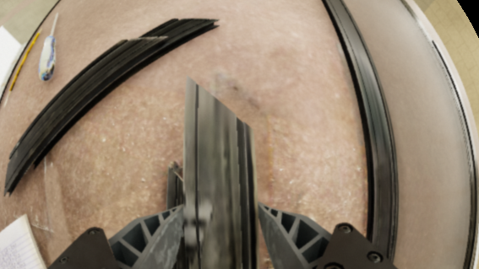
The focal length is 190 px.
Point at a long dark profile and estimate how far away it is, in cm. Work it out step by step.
Position in the image: (214, 134)
Opposite edges: (183, 202), (257, 200)
Span in the image = sqrt((257 - 183)^2 + (202 - 200)^2) = 74 px
Actual span ≈ 4.4 cm
Distance from the camera = focal length * actual span / span in the image = 190 * 4.4 / 74 = 11.3 cm
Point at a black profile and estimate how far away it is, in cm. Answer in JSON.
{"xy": [141, 51], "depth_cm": 17.3}
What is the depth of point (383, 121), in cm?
17.3
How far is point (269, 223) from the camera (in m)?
0.085
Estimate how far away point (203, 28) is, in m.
0.203
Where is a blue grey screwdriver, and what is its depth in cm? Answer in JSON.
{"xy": [49, 59], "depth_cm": 18.0}
